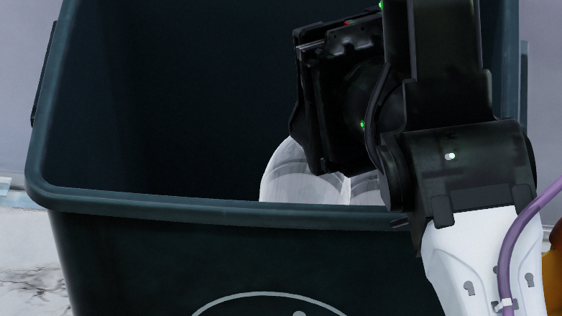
<question>Please tell me the depth of the surface at (554,90) as seen from the camera. Give it in metres. Number only.</question>
<answer>1.76</answer>
<question>Give me the depth of the surface at (473,298). Give it in metres. Number only.</question>
<answer>1.21</answer>
<question>Could you estimate how far the surface at (410,194) is from the camera in metres? Number only.</question>
<answer>1.25</answer>
<question>In terms of depth, which comes first from the camera: the surface at (334,47) or the surface at (129,8)?</question>
<answer>surface at (334,47)</answer>
<question>If I'm looking through this camera, how far away is the surface at (195,229) in metres? Number only.</question>
<answer>1.42</answer>
<question>Could you tell me how far apart the surface at (473,298) and the surface at (396,150) really are in metres? Number only.</question>
<answer>0.11</answer>
